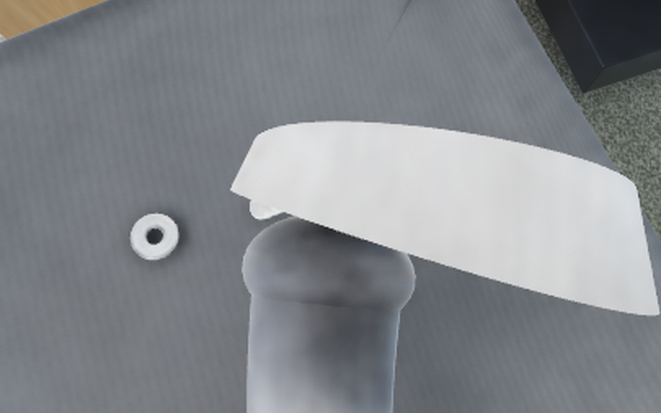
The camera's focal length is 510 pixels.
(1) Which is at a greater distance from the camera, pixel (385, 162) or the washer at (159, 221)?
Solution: The washer at (159, 221)
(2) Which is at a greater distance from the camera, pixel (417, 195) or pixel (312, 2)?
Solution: Pixel (312, 2)
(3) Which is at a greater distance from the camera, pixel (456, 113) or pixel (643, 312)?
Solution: Pixel (456, 113)
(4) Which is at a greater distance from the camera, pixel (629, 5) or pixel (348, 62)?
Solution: Pixel (629, 5)
